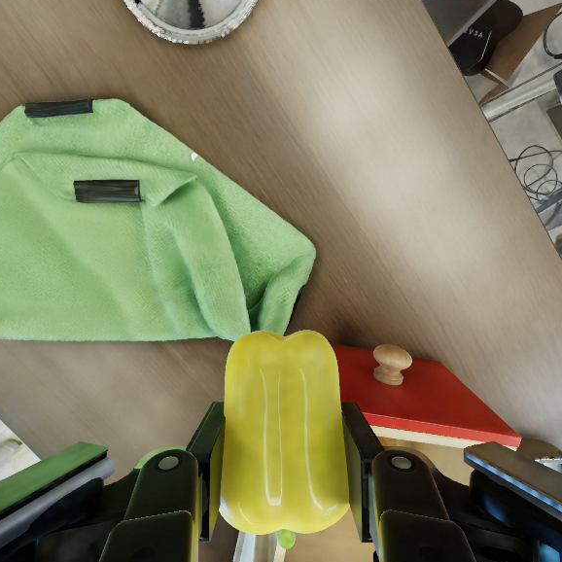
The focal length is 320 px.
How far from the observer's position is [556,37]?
0.79m

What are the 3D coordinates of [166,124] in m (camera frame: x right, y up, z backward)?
(-0.079, 0.107, -0.220)

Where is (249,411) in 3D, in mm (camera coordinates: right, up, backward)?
(-9, -38, -96)

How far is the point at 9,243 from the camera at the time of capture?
237mm

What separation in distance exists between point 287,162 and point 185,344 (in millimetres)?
160

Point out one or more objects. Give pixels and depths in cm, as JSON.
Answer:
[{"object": "green cloth", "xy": [135, 201], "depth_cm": 22.0}, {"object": "yellow bell pepper", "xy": [291, 392], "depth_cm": 9.7}]

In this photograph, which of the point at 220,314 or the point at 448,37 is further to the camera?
the point at 448,37

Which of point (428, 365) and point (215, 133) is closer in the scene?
point (215, 133)

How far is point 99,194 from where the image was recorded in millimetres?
221

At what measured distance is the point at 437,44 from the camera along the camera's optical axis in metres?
0.20

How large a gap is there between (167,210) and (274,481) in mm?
180

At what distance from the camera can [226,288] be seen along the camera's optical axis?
21.8 cm

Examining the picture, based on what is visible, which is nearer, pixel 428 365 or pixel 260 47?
pixel 260 47

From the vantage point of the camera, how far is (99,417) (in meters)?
0.28

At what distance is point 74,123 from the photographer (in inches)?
8.44

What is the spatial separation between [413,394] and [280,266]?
0.394 ft

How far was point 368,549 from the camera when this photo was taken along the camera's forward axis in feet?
0.74

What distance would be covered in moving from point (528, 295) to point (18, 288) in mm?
385
